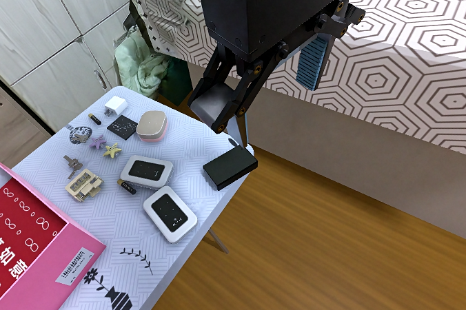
How wide is the rounded case at [152, 123], so I know how far to open the claw? approximately 6.2 cm
How wide does the black power bank at [227, 162] measure? approximately 5.2 cm
Tell me if the white wifi router at [172, 226] would slide into a 8 cm opening without touching the sides. yes
